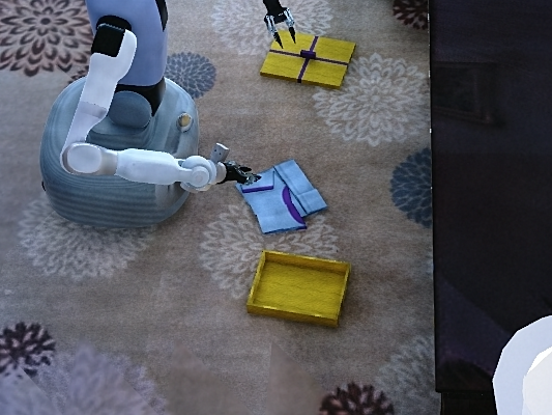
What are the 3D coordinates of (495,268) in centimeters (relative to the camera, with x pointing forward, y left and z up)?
(362.1, -59.5, -16.4)

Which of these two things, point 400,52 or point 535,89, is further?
point 400,52

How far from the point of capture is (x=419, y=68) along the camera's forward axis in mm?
4875

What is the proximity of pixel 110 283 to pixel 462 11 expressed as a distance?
1430 millimetres

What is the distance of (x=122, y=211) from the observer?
428.3 centimetres

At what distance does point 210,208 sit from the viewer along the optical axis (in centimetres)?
447.5

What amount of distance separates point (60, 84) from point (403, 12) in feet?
4.33

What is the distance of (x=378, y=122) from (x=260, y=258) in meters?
0.76

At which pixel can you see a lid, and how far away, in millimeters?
(293,59), 4902 millimeters

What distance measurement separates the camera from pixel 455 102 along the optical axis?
403.8 centimetres

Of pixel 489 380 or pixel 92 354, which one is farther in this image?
pixel 92 354

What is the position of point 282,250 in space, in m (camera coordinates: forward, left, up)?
(4.344, -0.020, -0.140)

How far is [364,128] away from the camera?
4.69 m

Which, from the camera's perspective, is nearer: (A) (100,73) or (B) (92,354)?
(A) (100,73)

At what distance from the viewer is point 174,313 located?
4194 mm

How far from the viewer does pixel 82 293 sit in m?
4.26

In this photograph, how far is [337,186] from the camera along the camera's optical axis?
4.52 metres

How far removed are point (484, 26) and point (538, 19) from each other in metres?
0.18

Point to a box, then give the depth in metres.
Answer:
[291, 293], 4.225 metres
